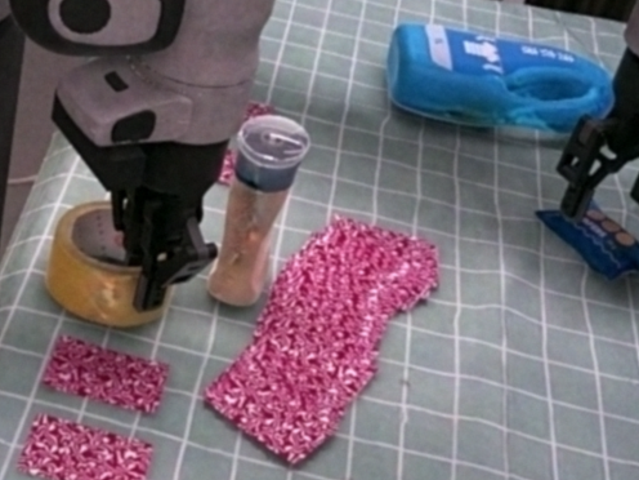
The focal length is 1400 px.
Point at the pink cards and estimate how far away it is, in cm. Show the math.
Pixel: (300, 345)
Endpoints: (273, 321), (370, 377)
Size in pixels = √((370 − 273)² + (377 − 321)²) = 112 px
Real size ≈ 8.9 cm
Distance from the camera = focal length × real size / size in pixels = 1400 × 8.9 / 112 = 111.2 cm
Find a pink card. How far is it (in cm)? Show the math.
Pixel: (56, 457)
Endpoints: (27, 441), (146, 474)
Size in pixels = √((146 − 27)² + (474 − 441)²) = 123 px
Real size ≈ 8.6 cm
Distance from the camera = focal length × real size / size in pixels = 1400 × 8.6 / 123 = 97.9 cm
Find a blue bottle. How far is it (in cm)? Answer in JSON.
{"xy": [441, 69], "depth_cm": 138.1}
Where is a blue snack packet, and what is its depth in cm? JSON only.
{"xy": [597, 229], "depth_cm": 125.3}
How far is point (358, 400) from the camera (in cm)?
106.4
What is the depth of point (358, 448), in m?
1.022
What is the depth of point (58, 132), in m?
1.329
